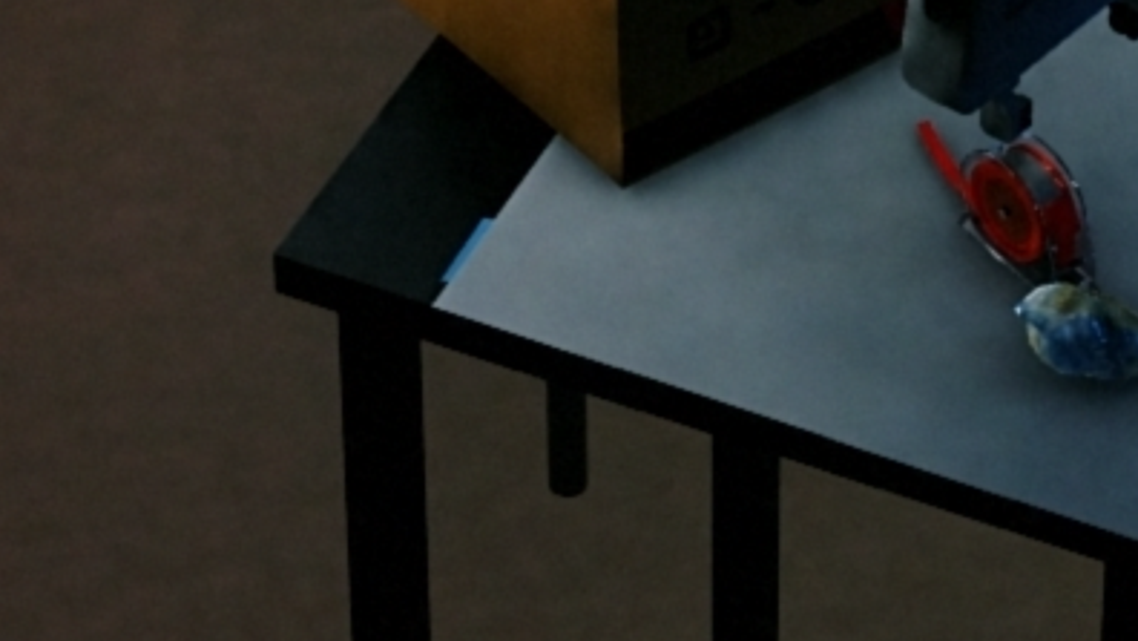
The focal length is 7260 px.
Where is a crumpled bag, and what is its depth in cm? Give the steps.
Position in the image: (1122, 331)
Edges: (1076, 372), (1088, 290)
Apparent span = sqrt((1088 - 1076)^2 + (372 - 290)^2) = 83 px
Real span: about 3.8 cm
Distance from the camera = focal length * real span / apparent span = 7260 * 3.8 / 83 = 332.4 cm
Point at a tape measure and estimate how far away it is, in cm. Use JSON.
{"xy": [1004, 219], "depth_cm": 334.9}
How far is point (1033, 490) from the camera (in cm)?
324.4
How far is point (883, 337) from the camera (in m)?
3.321
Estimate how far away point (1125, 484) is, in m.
3.247
